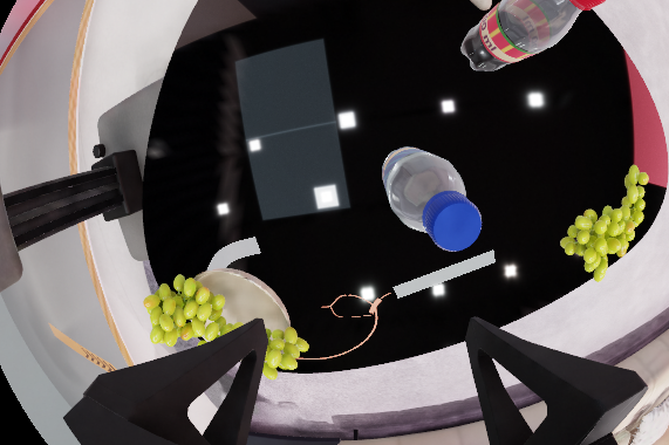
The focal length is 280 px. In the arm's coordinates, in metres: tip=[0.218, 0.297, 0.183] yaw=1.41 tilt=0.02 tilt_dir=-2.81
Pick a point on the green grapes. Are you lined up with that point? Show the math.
Green grapes: pixel (195, 298)
Going straight down, the gripper lands at: (368, 192)
Error right in the picture ≈ -0.266 m
Error up in the picture ≈ -0.151 m
Picture right, in the arm's axes = (cos(yaw), sin(yaw)) = (cos(1.41), sin(1.41)) = (0.160, 0.987)
Picture up, in the arm's axes = (-sin(yaw), cos(yaw)) = (-0.987, 0.160)
Move = error right × picture right + error up × picture up = -0.266 × (0.160, 0.987) + (-0.151) × (-0.987, 0.160) = (0.106, -0.287) m
Target = tip + move = (0.218, 0.297) + (0.106, -0.287) = (0.324, 0.010) m
Length of the move = √(0.106² + (-0.287)²) = 0.306 m
Lined up (within 0.02 m)? 0.306 ≥ 0.02, so no
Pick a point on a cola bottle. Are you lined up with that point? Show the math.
Cola bottle: pixel (541, 20)
Going straight down, the gripper lands at: (368, 192)
Error right in the picture ≈ 0.138 m
Error up in the picture ≈ 0.180 m
Picture right, in the arm's axes = (cos(yaw), sin(yaw)) = (cos(1.41), sin(1.41)) = (0.160, 0.987)
Picture up, in the arm's axes = (-sin(yaw), cos(yaw)) = (-0.987, 0.160)
Move = error right × picture right + error up × picture up = 0.138 × (0.160, 0.987) + 0.180 × (-0.987, 0.160) = (-0.156, 0.165) m
Target = tip + move = (0.218, 0.297) + (-0.156, 0.165) = (0.062, 0.462) m
Length of the move = √((-0.156)² + 0.165²) = 0.227 m
Lined up (within 0.02 m)? 0.227 ≥ 0.02, so no
